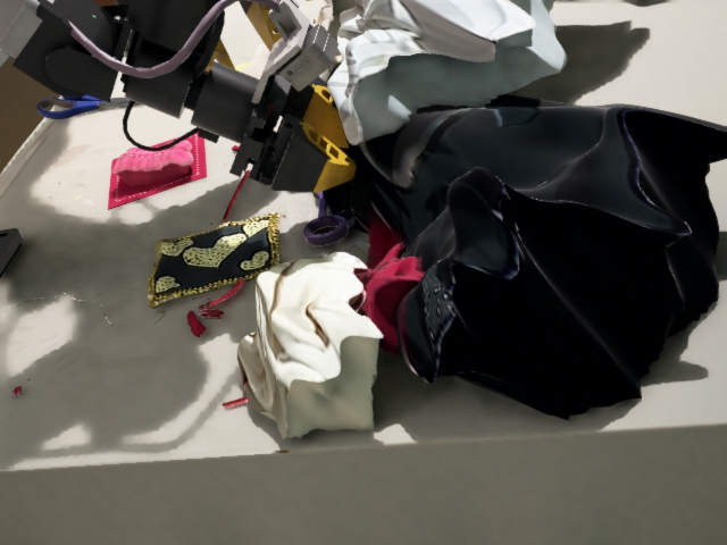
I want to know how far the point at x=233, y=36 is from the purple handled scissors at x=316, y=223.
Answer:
Around 51.1 centimeters.
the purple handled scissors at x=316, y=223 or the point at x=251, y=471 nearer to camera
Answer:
Going with the point at x=251, y=471.
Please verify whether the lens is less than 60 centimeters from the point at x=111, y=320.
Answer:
Nope
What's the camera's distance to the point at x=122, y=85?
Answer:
Somewhere near 133.4 centimeters.
